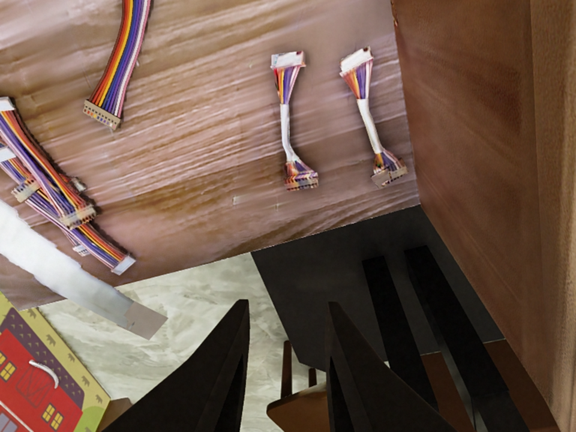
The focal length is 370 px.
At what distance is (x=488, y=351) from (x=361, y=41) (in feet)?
4.29

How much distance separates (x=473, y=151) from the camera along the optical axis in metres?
0.16

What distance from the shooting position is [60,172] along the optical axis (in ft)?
0.98

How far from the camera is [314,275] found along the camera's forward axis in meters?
0.84

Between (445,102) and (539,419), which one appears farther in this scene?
(539,419)

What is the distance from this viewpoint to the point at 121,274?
0.35 meters

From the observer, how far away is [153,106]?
270mm

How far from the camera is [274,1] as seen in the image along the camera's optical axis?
23.6 centimetres

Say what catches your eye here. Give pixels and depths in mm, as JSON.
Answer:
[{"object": "multicolored wire connector", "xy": [115, 68], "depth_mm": 255}]

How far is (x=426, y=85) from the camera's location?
0.666 feet

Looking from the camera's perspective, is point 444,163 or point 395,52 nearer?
point 444,163

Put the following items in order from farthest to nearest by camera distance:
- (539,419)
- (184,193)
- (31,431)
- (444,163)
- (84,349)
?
(84,349)
(31,431)
(539,419)
(184,193)
(444,163)

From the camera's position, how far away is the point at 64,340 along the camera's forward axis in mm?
1307

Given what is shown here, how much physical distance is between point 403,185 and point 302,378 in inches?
49.56

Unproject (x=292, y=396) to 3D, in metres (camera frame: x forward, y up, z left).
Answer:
(1.034, -0.510, -0.012)

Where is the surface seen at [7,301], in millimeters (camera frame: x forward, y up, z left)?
(1128, -263, 867)

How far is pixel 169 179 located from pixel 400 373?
0.46 m

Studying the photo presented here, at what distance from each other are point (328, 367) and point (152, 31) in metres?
0.24
